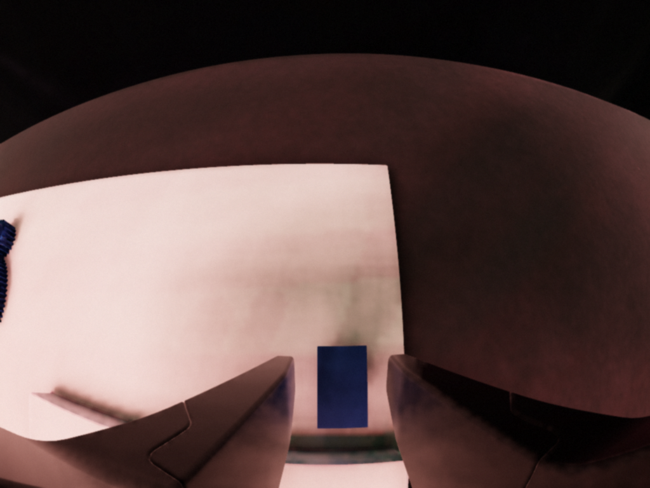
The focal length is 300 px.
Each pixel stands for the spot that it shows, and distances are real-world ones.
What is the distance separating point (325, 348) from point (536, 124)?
19.4cm

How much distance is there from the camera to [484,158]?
0.136 m

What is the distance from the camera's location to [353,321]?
0.099 metres

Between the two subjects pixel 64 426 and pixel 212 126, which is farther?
pixel 212 126

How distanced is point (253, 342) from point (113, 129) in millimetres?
166

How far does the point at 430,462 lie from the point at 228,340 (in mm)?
77

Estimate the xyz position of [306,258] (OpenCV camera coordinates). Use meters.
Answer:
(-0.007, 0.005, 0.108)

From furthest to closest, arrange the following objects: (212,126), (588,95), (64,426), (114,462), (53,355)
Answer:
(588,95)
(212,126)
(53,355)
(64,426)
(114,462)

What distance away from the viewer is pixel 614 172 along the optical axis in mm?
140

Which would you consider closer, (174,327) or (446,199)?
(174,327)

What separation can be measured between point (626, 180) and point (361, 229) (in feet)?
0.726

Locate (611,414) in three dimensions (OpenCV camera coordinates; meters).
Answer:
(0.144, 0.086, 0.080)

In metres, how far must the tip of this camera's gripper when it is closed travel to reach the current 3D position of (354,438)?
0.034

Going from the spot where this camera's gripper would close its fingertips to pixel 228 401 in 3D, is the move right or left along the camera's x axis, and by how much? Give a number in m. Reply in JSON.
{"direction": "left", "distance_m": 0.018}

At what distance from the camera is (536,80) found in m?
0.176

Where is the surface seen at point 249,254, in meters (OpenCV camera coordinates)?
(-0.028, 0.004, 0.108)

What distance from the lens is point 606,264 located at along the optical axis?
11.2 centimetres

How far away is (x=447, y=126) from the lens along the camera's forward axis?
14.5 centimetres

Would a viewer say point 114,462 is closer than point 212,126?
Yes

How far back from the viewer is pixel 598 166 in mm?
141

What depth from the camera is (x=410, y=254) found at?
115 millimetres

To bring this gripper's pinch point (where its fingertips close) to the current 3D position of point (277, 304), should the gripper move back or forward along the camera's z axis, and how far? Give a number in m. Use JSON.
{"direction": "forward", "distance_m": 0.032}

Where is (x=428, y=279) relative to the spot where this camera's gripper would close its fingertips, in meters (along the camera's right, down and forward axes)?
(0.036, -0.019, 0.042)

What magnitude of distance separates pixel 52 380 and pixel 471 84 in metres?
0.292

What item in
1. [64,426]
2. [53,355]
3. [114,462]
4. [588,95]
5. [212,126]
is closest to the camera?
[114,462]

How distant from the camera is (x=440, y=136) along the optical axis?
14.1 cm
